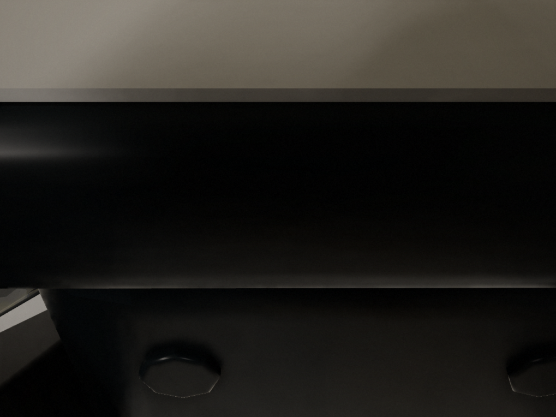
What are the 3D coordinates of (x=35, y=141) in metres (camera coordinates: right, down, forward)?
(-0.015, -0.004, 0.036)

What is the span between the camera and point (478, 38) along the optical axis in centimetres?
3.9

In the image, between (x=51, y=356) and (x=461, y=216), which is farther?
(x=51, y=356)

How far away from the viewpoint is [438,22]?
0.134 ft

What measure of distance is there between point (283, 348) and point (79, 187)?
25 mm

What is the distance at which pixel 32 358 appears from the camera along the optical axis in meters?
0.072

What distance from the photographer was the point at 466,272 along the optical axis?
0.043m

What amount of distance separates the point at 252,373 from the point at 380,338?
0.013 metres

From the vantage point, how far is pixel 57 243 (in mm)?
40

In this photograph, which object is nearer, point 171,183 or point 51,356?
point 171,183

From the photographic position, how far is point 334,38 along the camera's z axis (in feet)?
0.129

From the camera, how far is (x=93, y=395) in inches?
2.62

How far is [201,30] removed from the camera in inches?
1.58

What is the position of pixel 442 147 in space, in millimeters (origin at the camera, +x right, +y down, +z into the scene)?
(10, -4, 36)

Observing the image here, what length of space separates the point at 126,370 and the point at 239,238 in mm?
25

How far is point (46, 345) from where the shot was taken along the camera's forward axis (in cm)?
7.6

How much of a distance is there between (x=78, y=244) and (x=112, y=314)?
1.2 cm

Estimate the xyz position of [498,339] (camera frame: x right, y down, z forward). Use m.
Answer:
(0.020, 0.012, 0.053)

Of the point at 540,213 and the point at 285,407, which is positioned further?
the point at 285,407

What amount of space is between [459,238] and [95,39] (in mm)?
27
